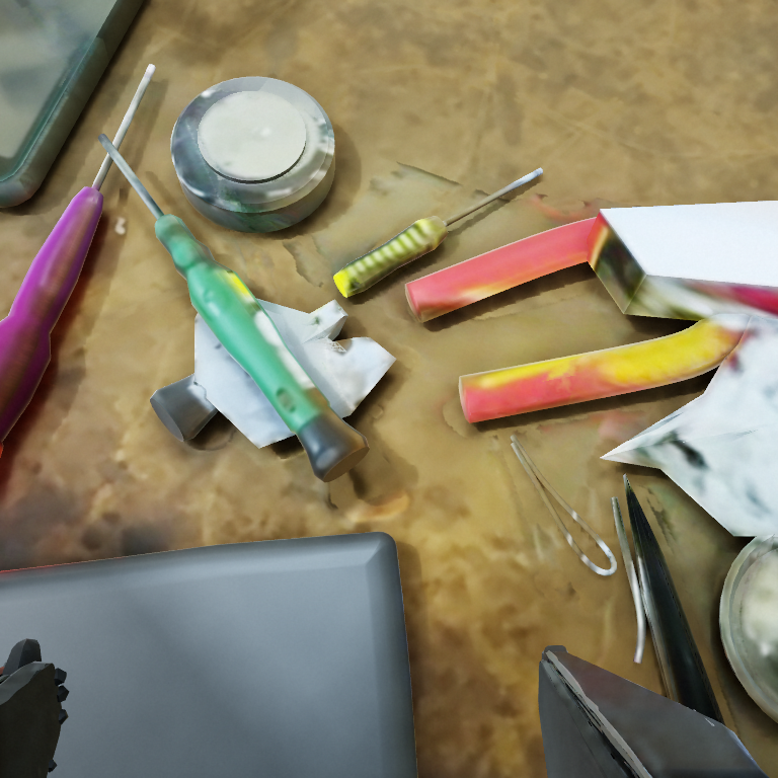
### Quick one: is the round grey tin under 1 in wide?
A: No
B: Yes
A: No

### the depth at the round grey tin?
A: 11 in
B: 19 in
A: 11 in

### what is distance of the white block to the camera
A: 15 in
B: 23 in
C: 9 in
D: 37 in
C: 9 in

